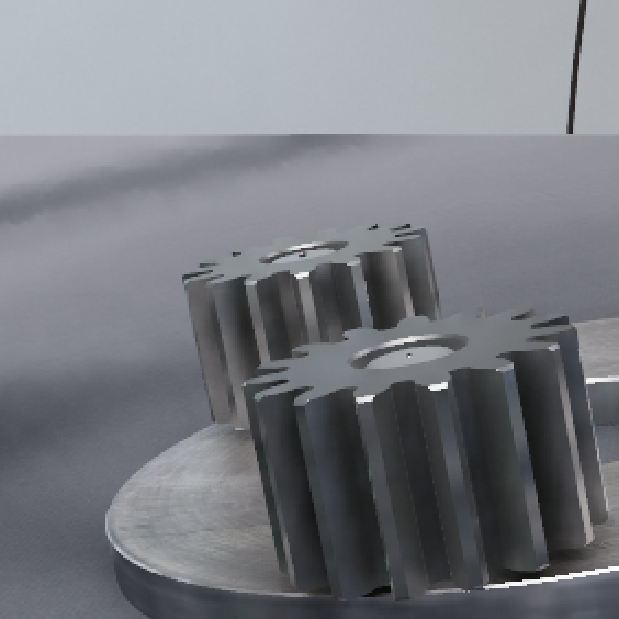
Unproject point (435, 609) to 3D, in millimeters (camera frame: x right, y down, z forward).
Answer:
(15, 36, 252)

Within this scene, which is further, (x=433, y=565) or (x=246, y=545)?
(x=246, y=545)

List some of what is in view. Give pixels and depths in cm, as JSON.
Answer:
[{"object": "gear", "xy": [477, 431], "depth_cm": 24.7}]

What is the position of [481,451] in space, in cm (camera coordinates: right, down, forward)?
(2.1, 1.7, 24.8)

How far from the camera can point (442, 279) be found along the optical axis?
0.49m

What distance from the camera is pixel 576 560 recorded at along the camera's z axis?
9.92 inches

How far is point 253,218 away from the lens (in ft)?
2.14

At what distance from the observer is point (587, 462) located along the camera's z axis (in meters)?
0.26

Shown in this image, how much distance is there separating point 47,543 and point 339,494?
100 mm

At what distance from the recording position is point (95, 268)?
613mm

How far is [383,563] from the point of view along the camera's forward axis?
0.826 feet

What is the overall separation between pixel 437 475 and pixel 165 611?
56mm

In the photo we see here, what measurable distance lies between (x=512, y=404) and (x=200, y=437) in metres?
0.12

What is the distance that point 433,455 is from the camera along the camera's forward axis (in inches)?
9.58

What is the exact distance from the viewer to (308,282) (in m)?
0.33
